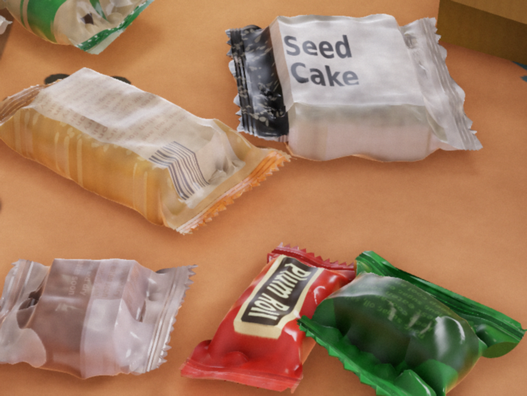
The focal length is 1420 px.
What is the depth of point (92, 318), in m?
0.365
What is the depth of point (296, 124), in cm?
44.5
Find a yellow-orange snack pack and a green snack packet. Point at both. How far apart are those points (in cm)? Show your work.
Yellow-orange snack pack: at (206, 167), depth ≈ 43.0 cm
Green snack packet: at (423, 355), depth ≈ 36.0 cm
Gap in the image plane ≈ 7.6 cm
Depth gap = 43.0 − 36.0 = 7.0 cm
Straight-line distance = √(gap in the image plane² + depth gap²) = √(7.6² + 7.0²) = 10.3 cm
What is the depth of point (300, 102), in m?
0.447
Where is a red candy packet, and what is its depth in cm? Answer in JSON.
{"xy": [274, 360], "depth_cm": 36.6}
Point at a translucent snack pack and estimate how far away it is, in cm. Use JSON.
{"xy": [134, 302], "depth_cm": 37.5}
